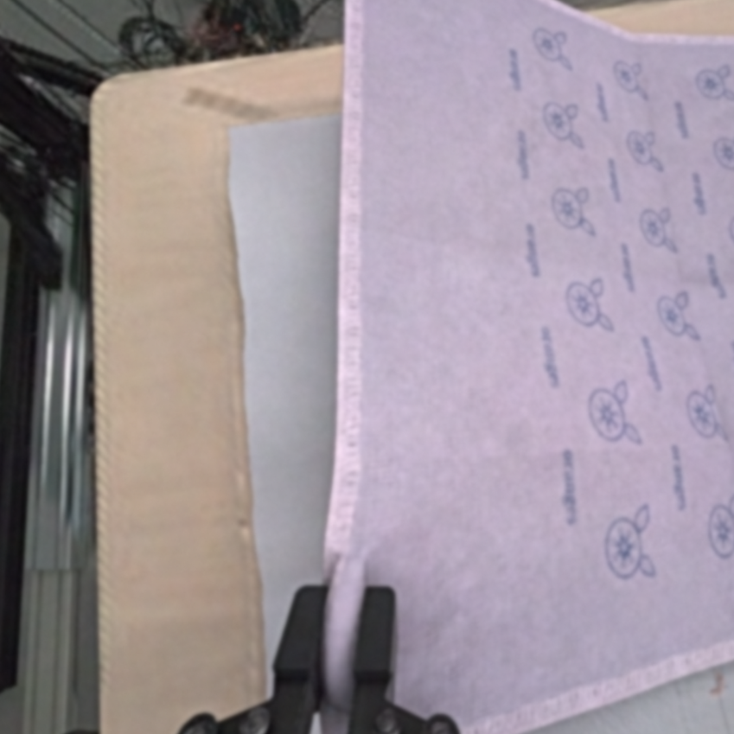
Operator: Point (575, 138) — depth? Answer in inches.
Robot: 7.4 in
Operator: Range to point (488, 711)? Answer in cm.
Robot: 12.5 cm
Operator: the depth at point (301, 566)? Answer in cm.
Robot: 22.1 cm
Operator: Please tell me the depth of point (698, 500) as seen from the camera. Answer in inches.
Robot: 6.1 in
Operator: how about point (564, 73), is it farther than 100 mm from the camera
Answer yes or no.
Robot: Yes
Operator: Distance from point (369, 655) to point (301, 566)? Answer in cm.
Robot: 14.5 cm
